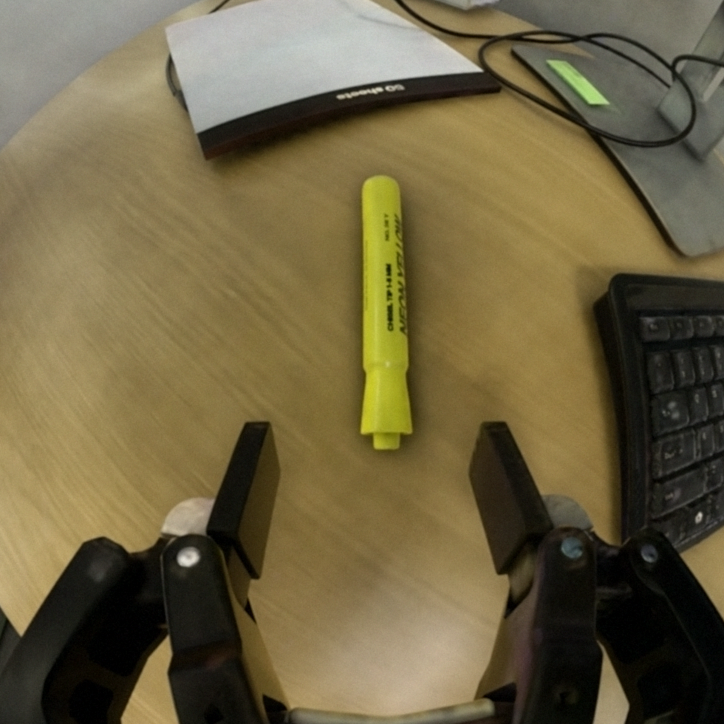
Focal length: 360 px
how much do we shift the wrist sideways to center the fingers on the yellow highlighter at (377, 333)
In centimetres, please.

Right by 0.2 cm.

how much do we shift the wrist sideways to center the fingers on the green sticky note at (592, 95)
In centimetres, please.

Right by 18.6 cm.

how much do we shift the wrist sideways to center the fingers on the white notepad at (315, 70)
In centimetres, please.

Left by 3.5 cm.

how much do we shift the wrist sideways to center the fingers on the black cable at (507, 37)
In centimetres, please.

Right by 13.8 cm.

